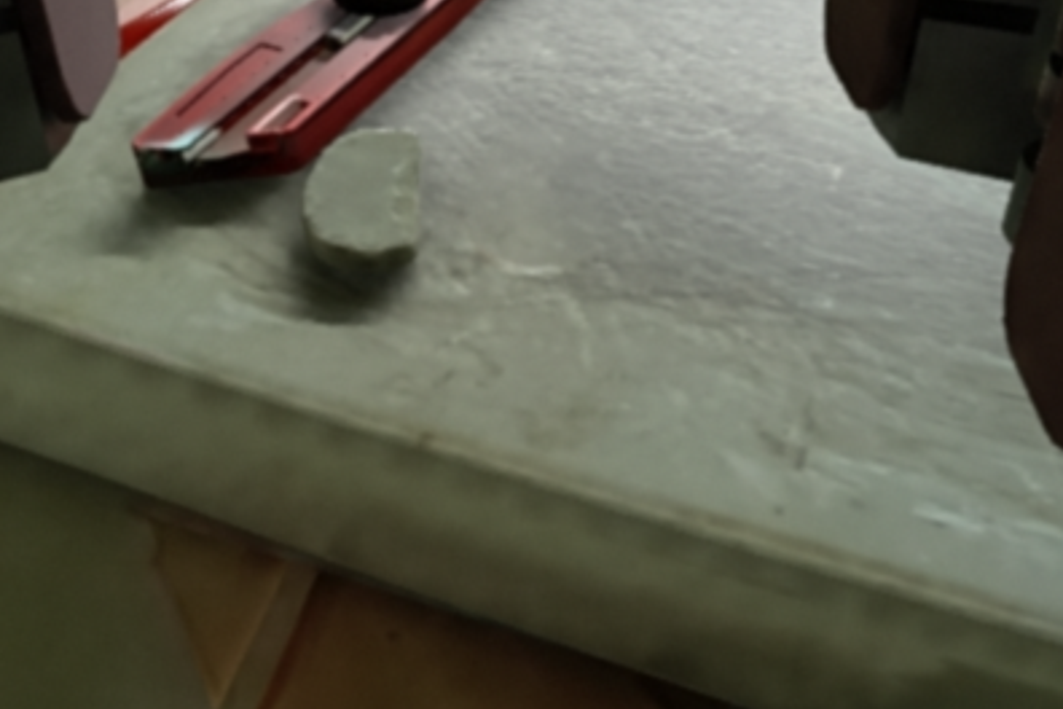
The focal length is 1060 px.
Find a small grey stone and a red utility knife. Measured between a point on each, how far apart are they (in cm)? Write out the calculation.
Small grey stone: at (379, 226), depth ~ 19.3 cm
Red utility knife: at (275, 108), depth ~ 21.3 cm
Offset in the image plane ~ 3.5 cm
Depth offset = 21.3 - 19.3 = 2.0 cm
Straight-line distance = sqrt(offset in the image plane**2 + depth offset**2) = sqrt(3.5**2 + 2.0**2) = 4.0 cm
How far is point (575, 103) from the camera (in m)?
0.233
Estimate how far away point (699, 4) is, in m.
0.273
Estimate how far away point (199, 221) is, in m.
0.206
